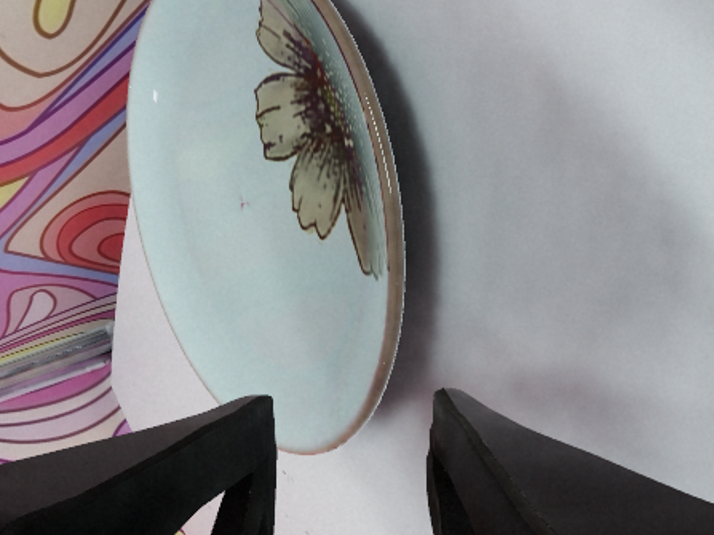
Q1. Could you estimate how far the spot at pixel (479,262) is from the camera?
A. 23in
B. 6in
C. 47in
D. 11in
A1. B

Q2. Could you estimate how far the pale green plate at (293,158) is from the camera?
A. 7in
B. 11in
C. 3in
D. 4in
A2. A

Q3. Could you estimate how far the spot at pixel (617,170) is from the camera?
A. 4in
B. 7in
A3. A

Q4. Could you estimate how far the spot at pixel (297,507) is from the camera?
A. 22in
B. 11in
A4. B

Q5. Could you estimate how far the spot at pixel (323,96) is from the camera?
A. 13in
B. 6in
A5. B

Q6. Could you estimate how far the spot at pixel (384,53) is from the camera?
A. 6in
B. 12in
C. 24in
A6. A

